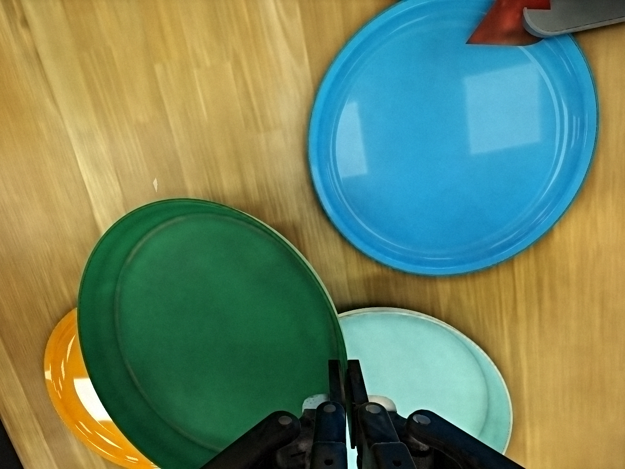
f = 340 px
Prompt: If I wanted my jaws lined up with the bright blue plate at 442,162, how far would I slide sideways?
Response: right by 7.1cm

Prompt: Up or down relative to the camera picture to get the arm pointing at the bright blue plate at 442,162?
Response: up

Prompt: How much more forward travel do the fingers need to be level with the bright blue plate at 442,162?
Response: about 6.3cm

